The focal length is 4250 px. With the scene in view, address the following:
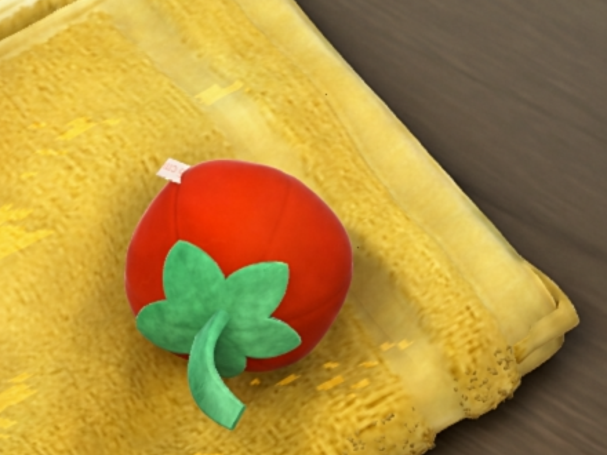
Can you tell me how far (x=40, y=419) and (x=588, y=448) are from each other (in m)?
0.139

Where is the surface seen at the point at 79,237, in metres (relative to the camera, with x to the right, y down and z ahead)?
(-0.056, 0.003, 1.067)

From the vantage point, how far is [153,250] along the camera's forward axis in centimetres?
102.8

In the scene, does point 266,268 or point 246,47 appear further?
point 246,47

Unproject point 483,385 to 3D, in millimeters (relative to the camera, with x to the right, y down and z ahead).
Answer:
(45, 39, 1062)

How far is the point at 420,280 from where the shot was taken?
106.5 centimetres

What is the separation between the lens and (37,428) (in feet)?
3.412

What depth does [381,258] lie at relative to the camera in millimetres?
1070

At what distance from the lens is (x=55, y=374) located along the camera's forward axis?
3.445 feet

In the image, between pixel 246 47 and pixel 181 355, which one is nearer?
pixel 181 355

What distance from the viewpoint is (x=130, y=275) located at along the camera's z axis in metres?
1.037

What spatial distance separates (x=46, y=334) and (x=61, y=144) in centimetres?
5.6

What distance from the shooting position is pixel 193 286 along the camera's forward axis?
1021mm

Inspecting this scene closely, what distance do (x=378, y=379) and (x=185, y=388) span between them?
5.1cm

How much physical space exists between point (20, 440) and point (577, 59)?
196 millimetres

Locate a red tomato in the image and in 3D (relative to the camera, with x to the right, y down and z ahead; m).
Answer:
[239, 230], at (-0.015, 0.001, 1.020)

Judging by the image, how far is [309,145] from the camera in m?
1.086
